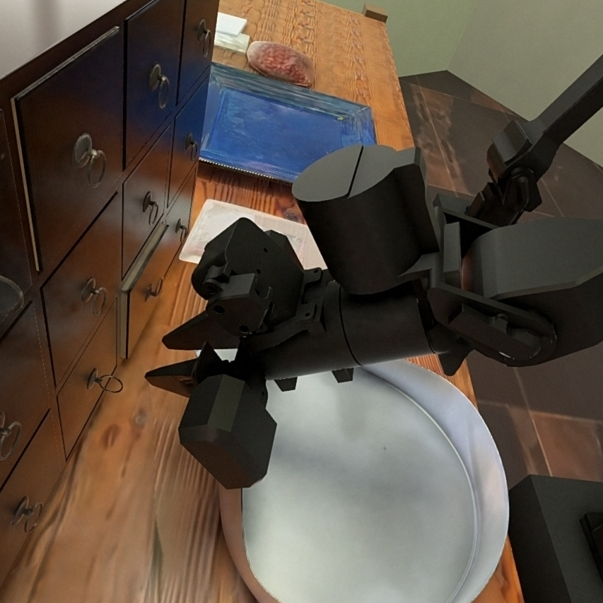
Let me know the depth of pixel (252, 454).
A: 16 cm
B: 87 cm
C: 49 cm
D: 28 cm
D

Give me the range from the camera to pixel (237, 326).
A: 28 cm
B: 95 cm
C: 175 cm
D: 51 cm
A

Where along the depth axis is pixel (565, 572), counting from the camera?
A: 42 cm
B: 67 cm
A

Depth estimate for pixel (565, 565), please.
A: 20 cm
B: 9 cm
C: 43 cm
D: 4 cm
C

Can you tell how far pixel (120, 177) is from the camera?
A: 31 cm
B: 48 cm
C: 74 cm
D: 114 cm
A

How far from the camera would you say pixel (435, 293) is?
A: 16 cm
B: 25 cm
B

